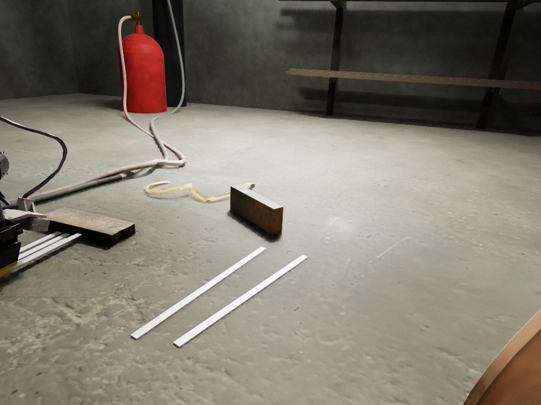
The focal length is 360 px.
1. Based on this photo, what's the distance between the flat strip at (66, 240) and the reddish-brown rectangular block at (69, 220)? [cm] Tell me briefly.
~7.8 cm
2. I need to know which is nearer the camera, the point at (531, 357) or the flat strip at (66, 240). Answer in a sentence.
It's the point at (531, 357).
3. How far away from the viewer does the straight strip at (255, 253) sit? [cm] Tell me briefly.
Roughly 78.1 cm.
4. Where along the depth axis is the reddish-brown rectangular block at (69, 220), counting from the camera? [cm] Tell me briefly.
About 83.3 cm from the camera.
5. what is distance of the point at (535, 322) to the camera
[cm] Answer in a sentence.
It's roughly 16.3 cm from the lens.
